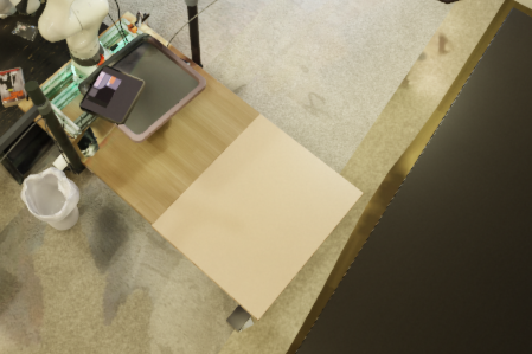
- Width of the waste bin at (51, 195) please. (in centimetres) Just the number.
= 22
